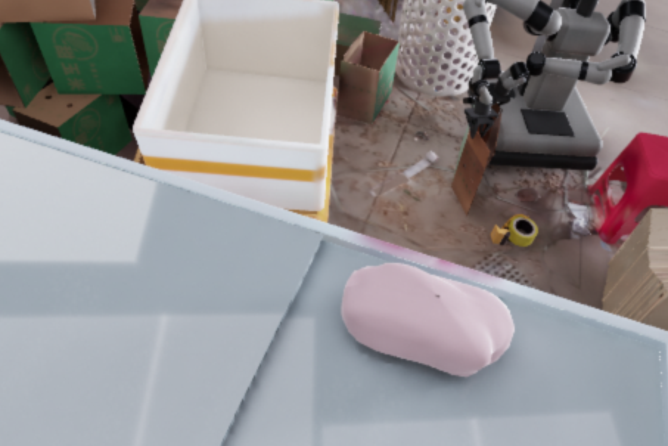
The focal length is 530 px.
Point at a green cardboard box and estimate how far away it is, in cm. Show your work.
Location: (354, 87)
Endpoints: (358, 121), (373, 34)
Apparent size = √((373 − 358)² + (121 − 34)²) = 88 px
Actual size ≈ 37.4 cm
Depth = focal length × actual size ÷ apparent size = 530 × 37.4 ÷ 88 = 225.2 cm
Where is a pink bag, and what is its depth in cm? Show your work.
Location: (392, 310)
Endpoints: (343, 292), (508, 345)
Apparent size = √((508 − 343)² + (345 − 292)²) = 173 px
Actual size ≈ 26.3 cm
Depth = focal length × actual size ÷ apparent size = 530 × 26.3 ÷ 173 = 80.6 cm
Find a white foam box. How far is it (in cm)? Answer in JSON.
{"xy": [199, 126], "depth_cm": 155.3}
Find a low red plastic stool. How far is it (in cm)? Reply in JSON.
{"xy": [656, 170], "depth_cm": 186.9}
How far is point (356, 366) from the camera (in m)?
0.81
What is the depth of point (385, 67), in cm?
217.3
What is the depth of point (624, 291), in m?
1.73
